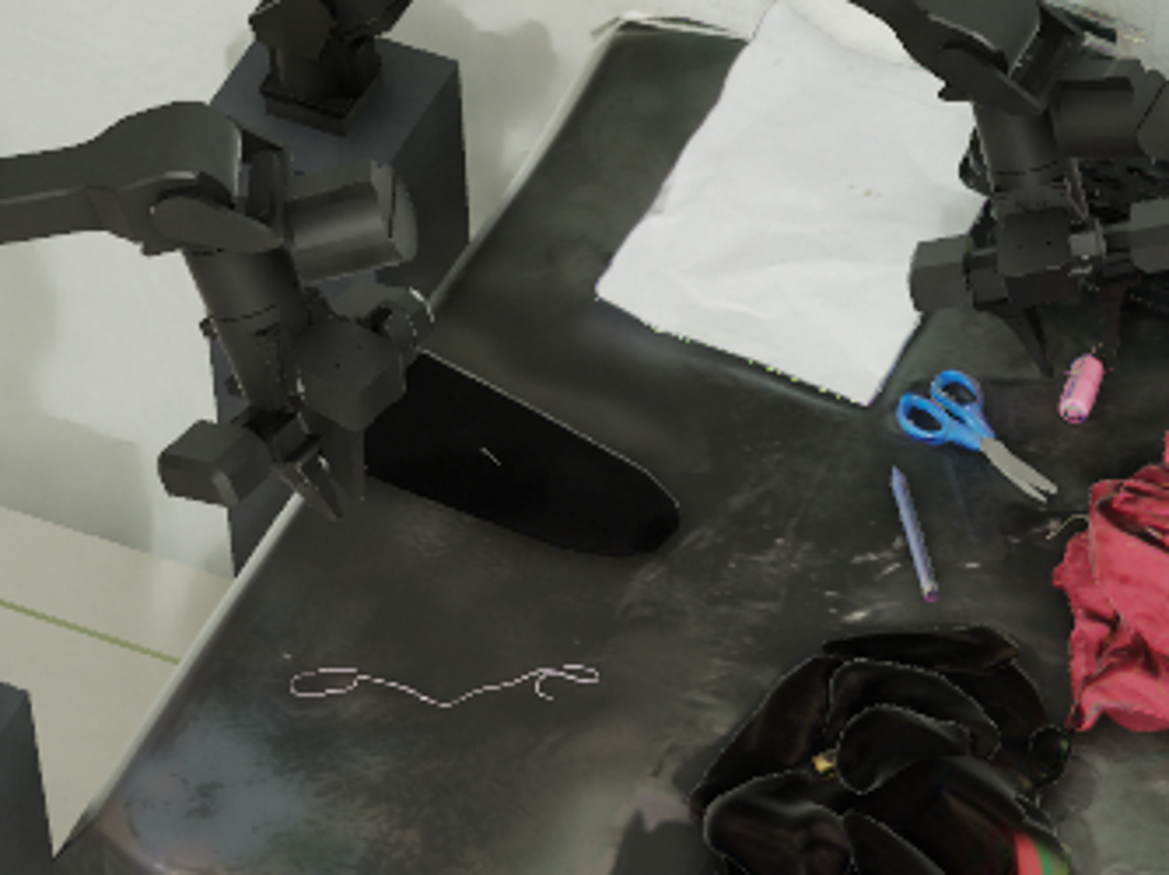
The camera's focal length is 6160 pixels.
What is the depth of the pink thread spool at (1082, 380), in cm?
425.1
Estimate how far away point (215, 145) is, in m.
3.470
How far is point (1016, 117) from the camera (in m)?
3.926
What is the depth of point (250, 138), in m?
3.514
